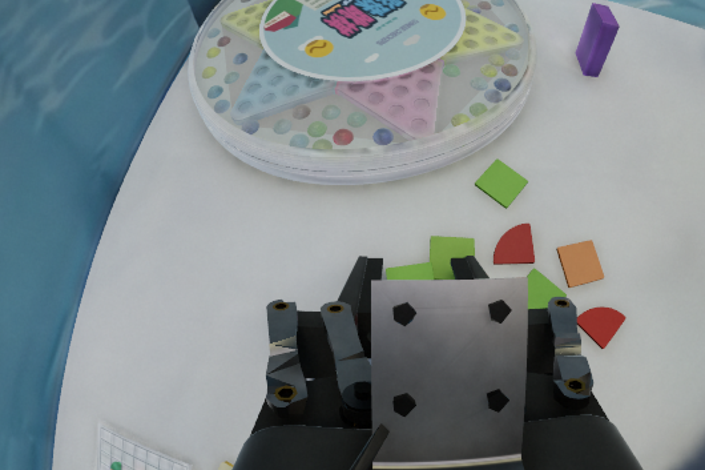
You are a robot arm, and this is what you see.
in gripper frame, up/down to the purple block at (600, 35), in centimetres?
Answer:
14.9 up
Along the line the hand is pointing, how far ahead of the fingertips does the purple block at (600, 35) lie, in centimetres? Leave out the unit.
Answer:
10.5
If I want the fingers aimed exactly at the spot at (508, 233), how do I shift them without going forward, in centimetres?
Answer:
5.7 to the right, 1.0 up
Distance the end effector must still advance to draw level with the spot at (508, 233), in centimetres? Leave out the unit.
Answer:
3.8
Project the fingertip-to-spot at (293, 61) vector onto the approach axis: how long is it, in centimetres? Leave out the unit.
Answer:
9.7
i need the depth for the spot at (426, 273)
(Unit: centimetres) Leave out the unit.
Answer:
21.3
How far across, left or right, is the purple block at (600, 35) from the jaws, in centimetres?
Answer:
15.1 to the right
